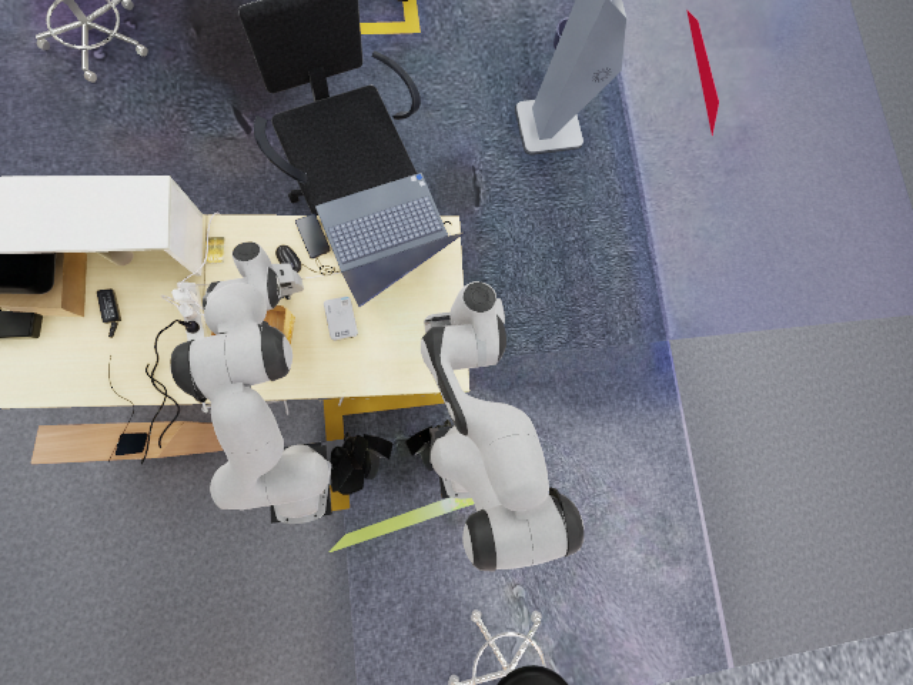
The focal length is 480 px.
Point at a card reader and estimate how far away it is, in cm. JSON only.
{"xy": [338, 326], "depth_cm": 151.4}
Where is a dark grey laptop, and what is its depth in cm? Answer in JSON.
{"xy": [371, 226], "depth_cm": 159.7}
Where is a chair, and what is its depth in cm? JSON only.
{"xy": [354, 127], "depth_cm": 196.5}
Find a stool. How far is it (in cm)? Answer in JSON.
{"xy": [89, 19], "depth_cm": 228.3}
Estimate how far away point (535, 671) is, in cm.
168.0
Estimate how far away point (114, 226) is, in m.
1.27
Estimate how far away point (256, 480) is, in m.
1.02
